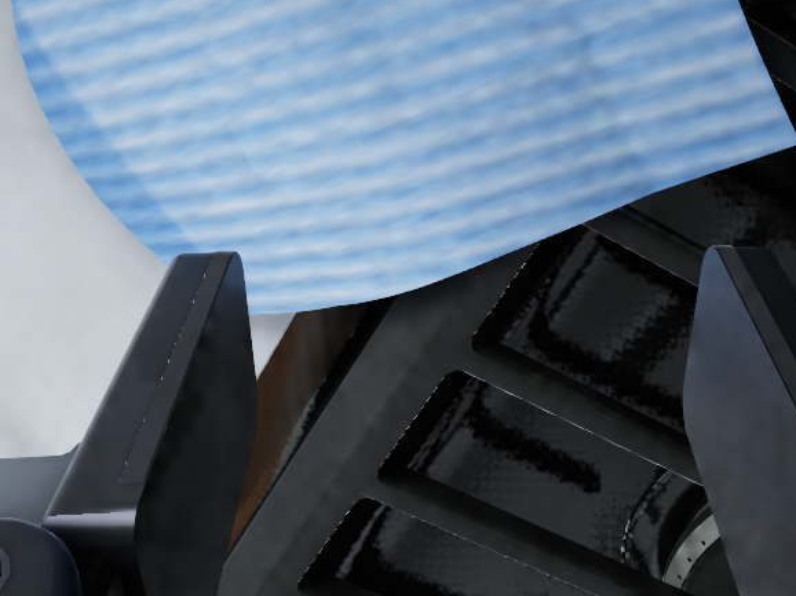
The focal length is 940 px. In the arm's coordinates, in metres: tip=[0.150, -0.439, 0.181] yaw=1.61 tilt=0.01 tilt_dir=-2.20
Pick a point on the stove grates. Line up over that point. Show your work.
Stove grates: at (339, 448)
Going straight down, the gripper lands at: (460, 27)
Offset right in the image ≈ -0.032 m
Offset up in the image ≈ -0.116 m
Image right, in the arm's axes = (cos(yaw), sin(yaw)) = (cos(1.61), sin(1.61)) = (-0.039, 0.999)
Image up, in the arm's axes = (-sin(yaw), cos(yaw)) = (-0.999, -0.039)
Move = offset right × image right + offset up × image up = -0.032 × (-0.039, 0.999) + (-0.116) × (-0.999, -0.039) = (0.117, -0.027) m
Goal = tip + move = (0.150, -0.439) + (0.117, -0.027) = (0.267, -0.466) m
Distance to move = √(0.117² + (-0.027)²) = 0.120 m
Lined up already (within 0.02 m)? 0.120 ≥ 0.02, so no
